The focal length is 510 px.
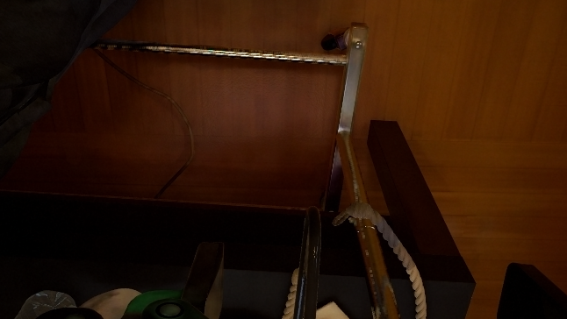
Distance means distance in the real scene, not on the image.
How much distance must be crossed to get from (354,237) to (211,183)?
0.34m

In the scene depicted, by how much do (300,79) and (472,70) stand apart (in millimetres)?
308

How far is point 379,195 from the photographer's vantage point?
1.05 metres

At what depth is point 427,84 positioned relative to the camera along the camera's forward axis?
3.089 feet

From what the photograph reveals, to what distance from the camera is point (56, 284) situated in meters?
0.57

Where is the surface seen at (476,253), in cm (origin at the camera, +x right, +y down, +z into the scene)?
(41.8, 20.5, 112.0)

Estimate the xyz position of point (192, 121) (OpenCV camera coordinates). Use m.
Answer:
(-0.172, -0.072, 0.974)

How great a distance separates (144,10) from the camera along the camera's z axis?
0.88 m

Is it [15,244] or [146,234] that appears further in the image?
[146,234]

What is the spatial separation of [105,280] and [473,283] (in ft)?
1.35

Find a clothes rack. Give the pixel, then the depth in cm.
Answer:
[347,159], 76.4 cm

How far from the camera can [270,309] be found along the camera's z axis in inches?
23.31

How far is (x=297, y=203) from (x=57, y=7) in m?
0.64

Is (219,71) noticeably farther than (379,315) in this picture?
Yes

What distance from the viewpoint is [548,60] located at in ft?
3.02

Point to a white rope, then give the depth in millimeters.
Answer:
(352, 210), 516 millimeters

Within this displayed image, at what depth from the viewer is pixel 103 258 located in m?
0.56

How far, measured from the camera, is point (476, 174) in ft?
3.38

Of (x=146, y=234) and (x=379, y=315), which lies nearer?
(x=379, y=315)
